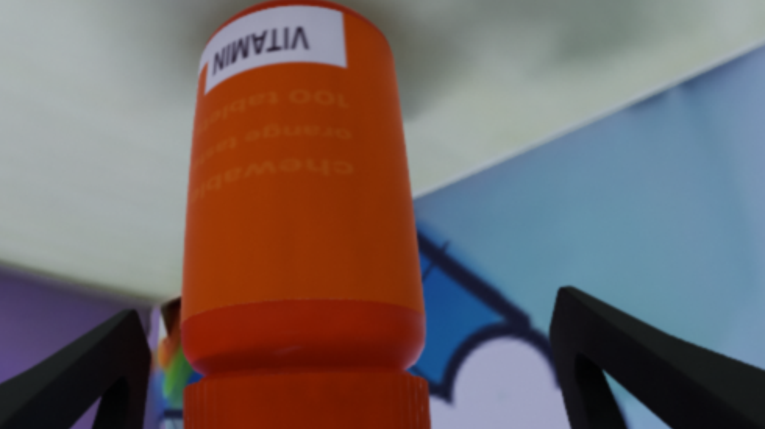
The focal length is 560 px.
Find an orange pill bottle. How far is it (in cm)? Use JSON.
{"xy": [325, 152], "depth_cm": 11.0}
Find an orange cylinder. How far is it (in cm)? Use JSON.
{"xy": [303, 412], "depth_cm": 8.8}
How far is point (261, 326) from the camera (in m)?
0.095
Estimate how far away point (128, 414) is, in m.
0.100
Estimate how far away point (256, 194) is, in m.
0.106
